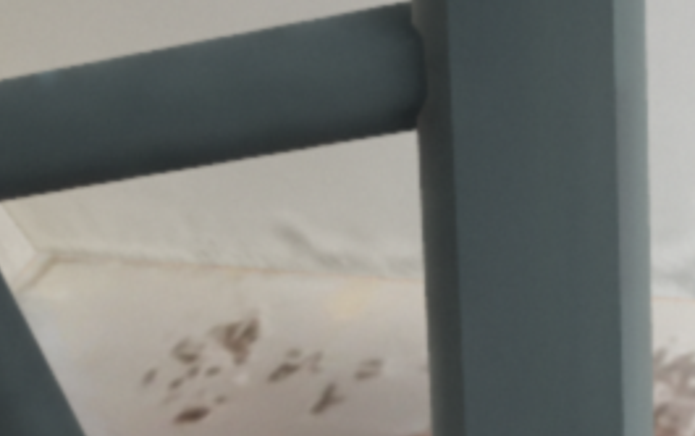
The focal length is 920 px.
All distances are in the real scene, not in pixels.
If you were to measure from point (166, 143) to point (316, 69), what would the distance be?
0.070ft

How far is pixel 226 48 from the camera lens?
0.387 ft

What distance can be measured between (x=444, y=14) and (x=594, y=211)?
1.08 inches

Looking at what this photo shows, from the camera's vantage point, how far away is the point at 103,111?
12.1 cm

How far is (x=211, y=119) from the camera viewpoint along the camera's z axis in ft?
0.39

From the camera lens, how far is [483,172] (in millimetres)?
105

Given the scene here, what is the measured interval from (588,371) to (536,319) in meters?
0.01

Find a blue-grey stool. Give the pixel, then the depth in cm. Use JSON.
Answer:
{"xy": [567, 416], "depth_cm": 11.3}

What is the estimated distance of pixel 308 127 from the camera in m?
0.12

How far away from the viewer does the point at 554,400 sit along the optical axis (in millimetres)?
112

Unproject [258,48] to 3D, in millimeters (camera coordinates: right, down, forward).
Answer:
(-10, -20, 116)

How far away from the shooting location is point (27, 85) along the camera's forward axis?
0.415 feet

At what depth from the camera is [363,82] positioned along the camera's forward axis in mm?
111

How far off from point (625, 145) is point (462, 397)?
37 mm

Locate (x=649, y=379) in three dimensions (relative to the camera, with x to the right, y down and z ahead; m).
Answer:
(0.041, 0.022, 0.119)
